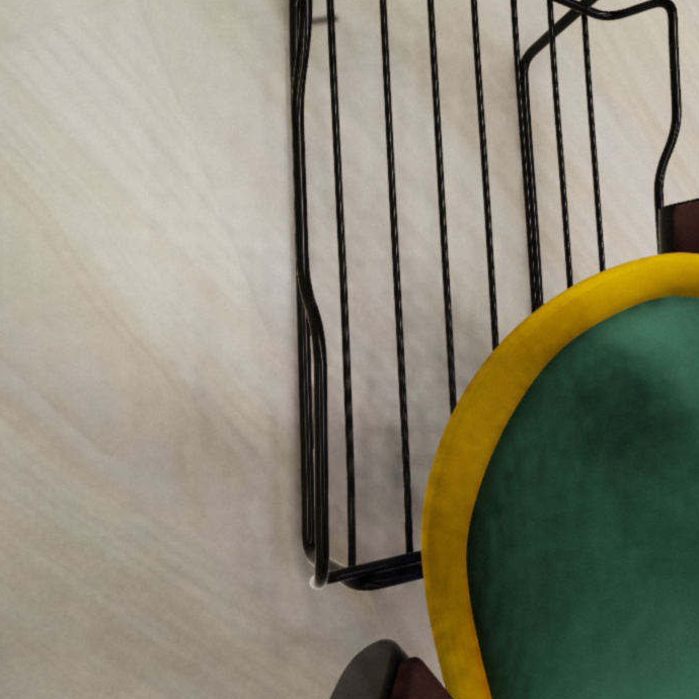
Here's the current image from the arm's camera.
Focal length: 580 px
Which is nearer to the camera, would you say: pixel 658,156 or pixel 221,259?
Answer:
pixel 221,259
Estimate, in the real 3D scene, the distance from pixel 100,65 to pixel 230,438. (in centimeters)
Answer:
approx. 11.9 cm
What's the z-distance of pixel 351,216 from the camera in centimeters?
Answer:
approx. 20.8 cm
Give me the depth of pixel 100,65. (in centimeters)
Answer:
approx. 17.7 cm
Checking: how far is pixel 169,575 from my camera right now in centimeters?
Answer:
approx. 16.9 cm
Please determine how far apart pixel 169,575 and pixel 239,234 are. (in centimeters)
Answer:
approx. 10.7 cm
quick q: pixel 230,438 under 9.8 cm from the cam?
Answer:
no
